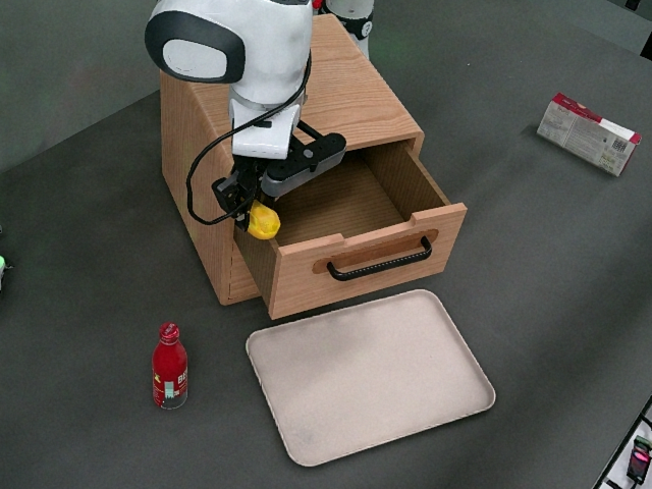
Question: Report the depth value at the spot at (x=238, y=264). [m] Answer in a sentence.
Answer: It's about 1.34 metres away.

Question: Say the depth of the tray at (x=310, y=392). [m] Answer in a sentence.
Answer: I'd say 1.31 metres.

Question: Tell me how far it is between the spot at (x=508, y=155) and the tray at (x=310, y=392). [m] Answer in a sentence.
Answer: I get 0.80 metres.

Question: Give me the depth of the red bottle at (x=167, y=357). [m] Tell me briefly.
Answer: Roughly 1.16 metres from the viewpoint.

